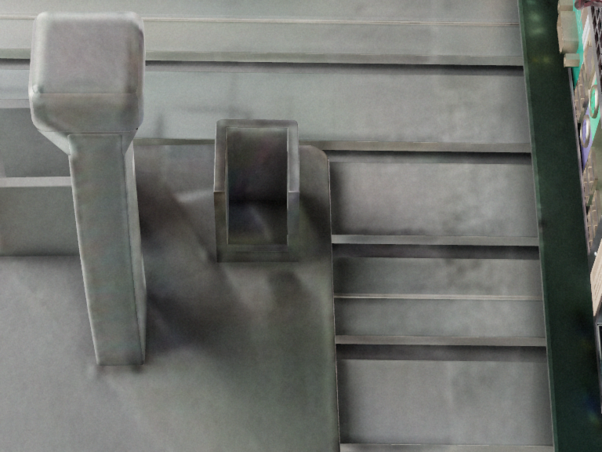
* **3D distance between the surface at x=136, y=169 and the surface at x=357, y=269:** 8.4 cm
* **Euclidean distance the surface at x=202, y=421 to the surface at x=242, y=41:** 16.3 cm
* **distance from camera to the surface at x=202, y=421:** 59.0 cm
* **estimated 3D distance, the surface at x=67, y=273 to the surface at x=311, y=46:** 13.3 cm
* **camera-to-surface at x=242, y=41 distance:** 68.8 cm
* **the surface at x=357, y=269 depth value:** 63.1 cm
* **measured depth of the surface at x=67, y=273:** 62.0 cm
